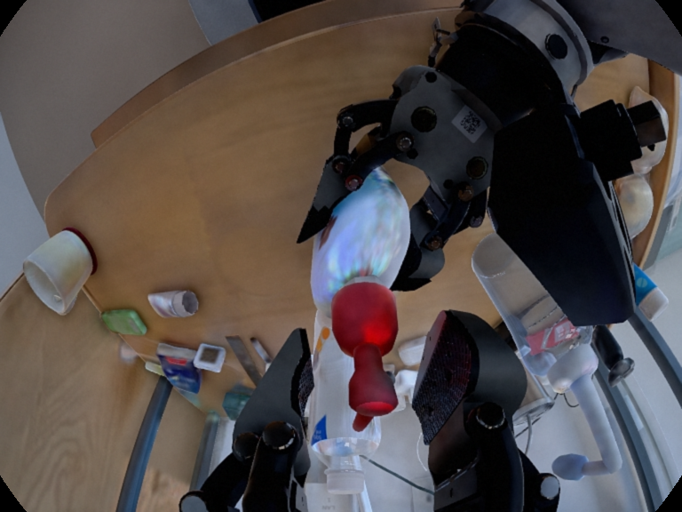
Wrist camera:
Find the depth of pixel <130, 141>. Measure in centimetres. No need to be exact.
about 21 centimetres
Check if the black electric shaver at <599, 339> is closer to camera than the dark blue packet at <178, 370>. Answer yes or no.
yes
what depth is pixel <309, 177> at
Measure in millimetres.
about 241 millimetres
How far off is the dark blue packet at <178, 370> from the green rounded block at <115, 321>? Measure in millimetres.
about 135 millimetres
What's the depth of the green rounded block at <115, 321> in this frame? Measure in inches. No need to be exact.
about 13 inches
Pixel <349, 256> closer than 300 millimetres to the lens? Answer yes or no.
yes
